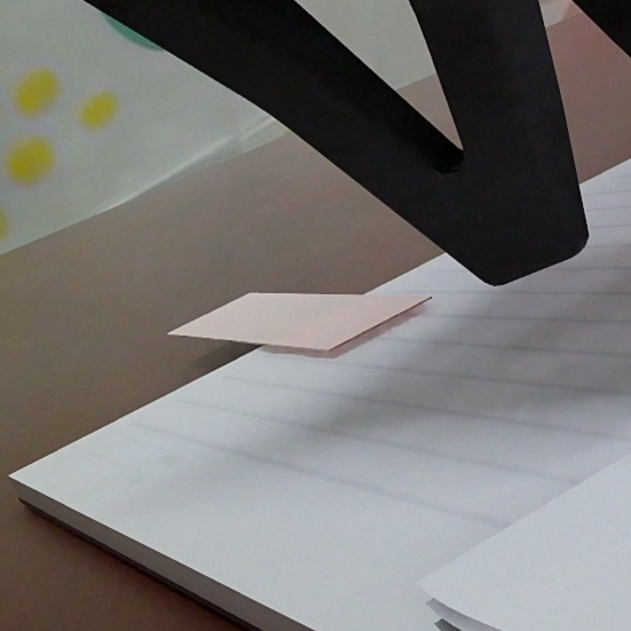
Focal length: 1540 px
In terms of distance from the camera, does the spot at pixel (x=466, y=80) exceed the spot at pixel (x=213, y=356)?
no

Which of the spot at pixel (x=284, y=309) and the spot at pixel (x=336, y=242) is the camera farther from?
the spot at pixel (x=336, y=242)

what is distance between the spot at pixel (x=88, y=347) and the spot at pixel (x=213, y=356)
79 mm

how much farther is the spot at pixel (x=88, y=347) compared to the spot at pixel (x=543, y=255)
193 mm

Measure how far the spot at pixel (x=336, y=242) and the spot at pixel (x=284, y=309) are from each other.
98 mm

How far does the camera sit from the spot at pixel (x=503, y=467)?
149 mm

